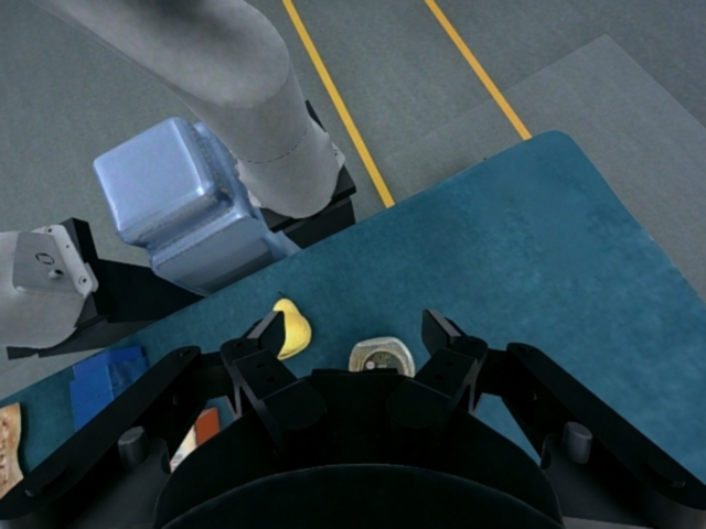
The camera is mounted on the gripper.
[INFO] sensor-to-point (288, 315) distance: 35.9 centimetres.
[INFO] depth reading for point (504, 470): 5.0 centimetres.
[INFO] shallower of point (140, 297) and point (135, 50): Point (135, 50).
